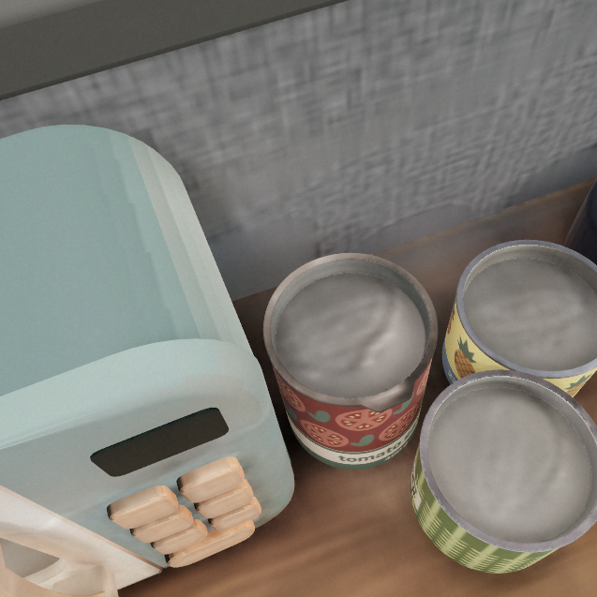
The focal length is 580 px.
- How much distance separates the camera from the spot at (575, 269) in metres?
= 0.248
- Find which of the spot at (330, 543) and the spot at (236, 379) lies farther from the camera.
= spot at (330, 543)
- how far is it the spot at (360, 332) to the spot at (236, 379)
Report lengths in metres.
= 0.090
